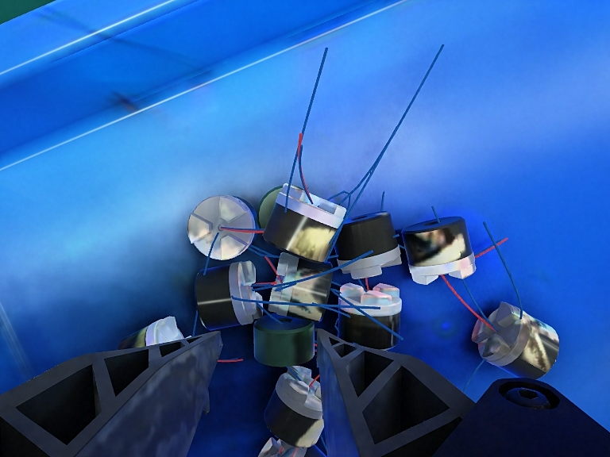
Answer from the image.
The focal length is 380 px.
The range from the camera to the buzzer at [292, 415] is 117 mm.
Relative to the camera, point [432, 340] sits at a depth of 134 mm.
Looking through the camera, point [134, 365] is about 76 mm away.
